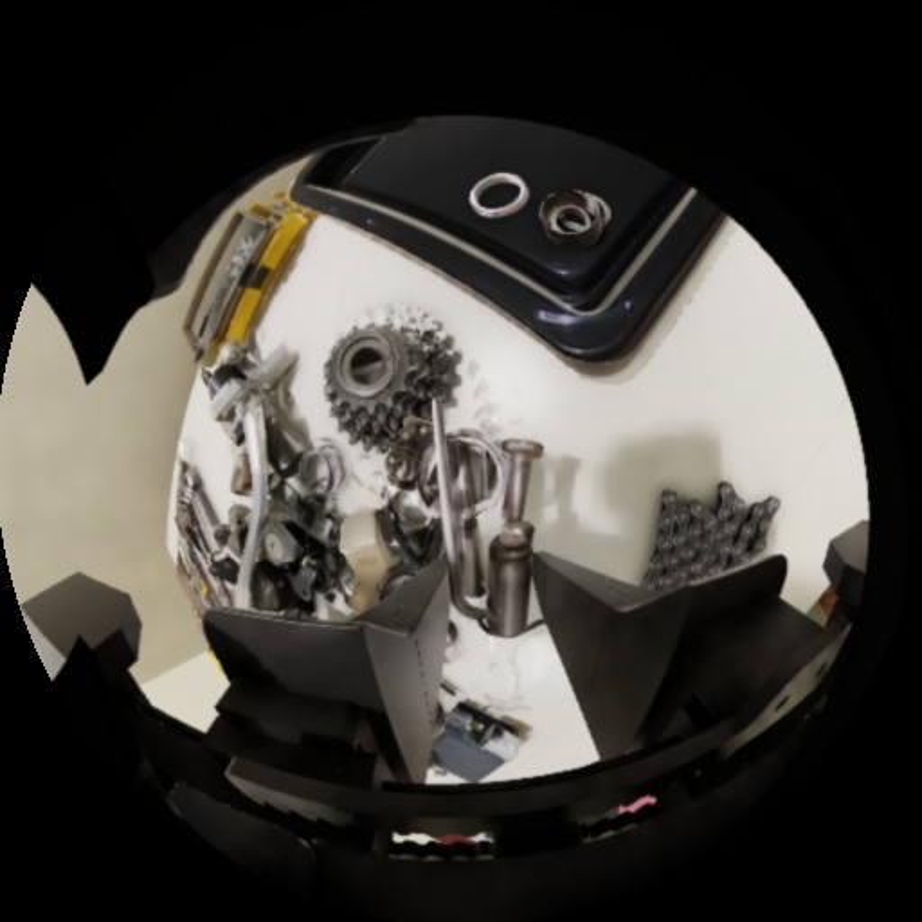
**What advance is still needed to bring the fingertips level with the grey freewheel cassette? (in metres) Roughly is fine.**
Roughly 0.07 meters

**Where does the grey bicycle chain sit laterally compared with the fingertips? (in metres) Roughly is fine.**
0.12 meters to the right

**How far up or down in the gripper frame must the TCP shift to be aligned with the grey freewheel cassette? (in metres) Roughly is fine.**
0.08 meters up

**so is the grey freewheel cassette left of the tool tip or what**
Yep

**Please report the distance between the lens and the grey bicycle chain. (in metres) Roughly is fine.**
Roughly 0.14 meters

